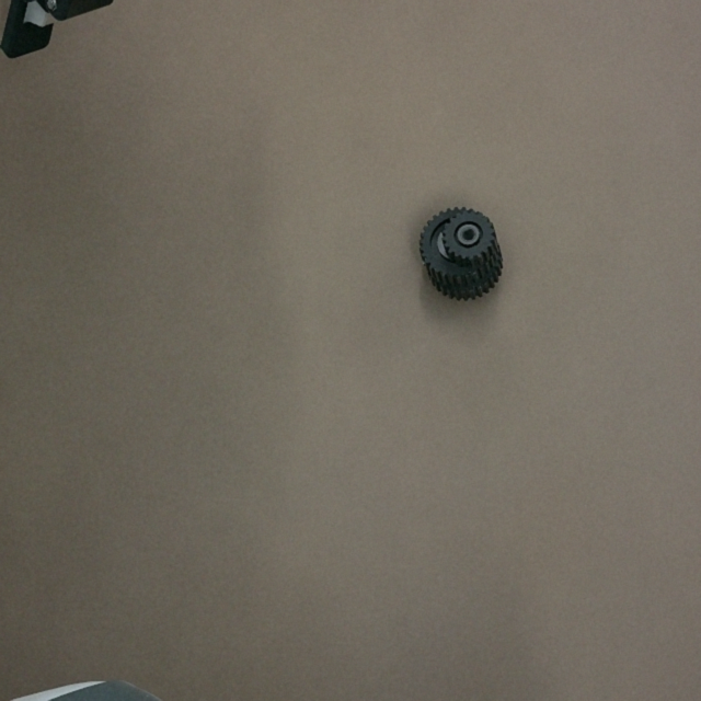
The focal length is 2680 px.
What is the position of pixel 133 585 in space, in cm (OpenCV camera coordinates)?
(-9.0, 9.8, 111.4)

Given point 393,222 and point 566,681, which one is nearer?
point 566,681

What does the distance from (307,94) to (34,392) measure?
0.179 m

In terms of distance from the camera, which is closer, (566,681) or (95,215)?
(566,681)

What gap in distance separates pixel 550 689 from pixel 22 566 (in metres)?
0.228

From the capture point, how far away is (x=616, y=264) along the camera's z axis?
3.721 feet

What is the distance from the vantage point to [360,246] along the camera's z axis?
1.154 metres

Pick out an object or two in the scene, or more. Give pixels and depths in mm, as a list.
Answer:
- small black gear (457, 238): 1117 mm

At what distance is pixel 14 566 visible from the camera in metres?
1.125

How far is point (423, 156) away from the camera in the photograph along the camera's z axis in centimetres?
116.5

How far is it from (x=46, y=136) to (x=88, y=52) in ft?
0.146

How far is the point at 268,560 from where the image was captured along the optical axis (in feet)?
3.640

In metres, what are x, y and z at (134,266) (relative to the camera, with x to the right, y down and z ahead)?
(-0.094, -0.036, 1.166)

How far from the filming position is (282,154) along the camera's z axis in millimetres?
1175

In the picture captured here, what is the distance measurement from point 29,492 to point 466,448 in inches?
7.35

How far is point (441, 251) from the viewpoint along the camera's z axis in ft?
3.687

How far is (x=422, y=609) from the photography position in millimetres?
1092
